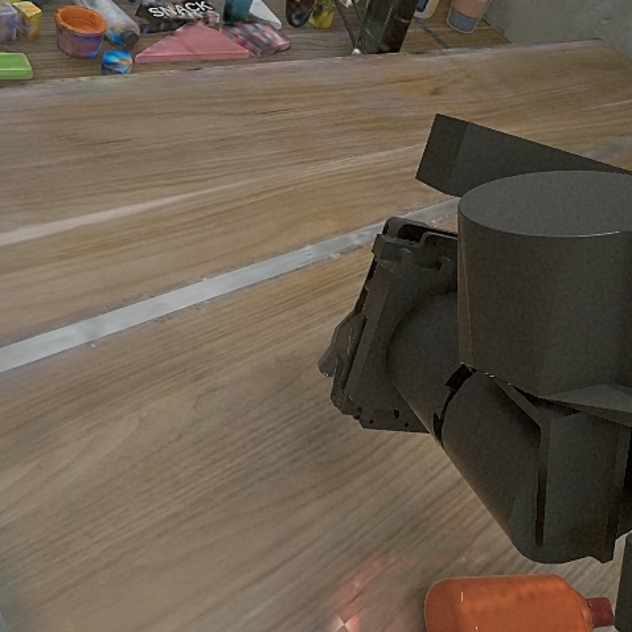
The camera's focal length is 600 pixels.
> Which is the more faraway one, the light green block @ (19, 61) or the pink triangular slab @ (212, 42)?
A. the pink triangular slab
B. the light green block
A
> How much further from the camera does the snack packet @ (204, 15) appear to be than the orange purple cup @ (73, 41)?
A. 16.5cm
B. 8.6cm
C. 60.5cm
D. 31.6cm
A
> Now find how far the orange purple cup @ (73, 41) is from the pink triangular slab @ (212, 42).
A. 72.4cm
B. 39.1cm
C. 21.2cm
C
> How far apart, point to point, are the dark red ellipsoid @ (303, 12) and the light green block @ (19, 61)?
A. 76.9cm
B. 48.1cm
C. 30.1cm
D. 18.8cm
B
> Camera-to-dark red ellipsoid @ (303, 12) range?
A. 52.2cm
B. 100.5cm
B
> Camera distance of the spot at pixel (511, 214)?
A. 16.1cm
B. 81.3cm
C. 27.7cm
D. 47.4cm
A
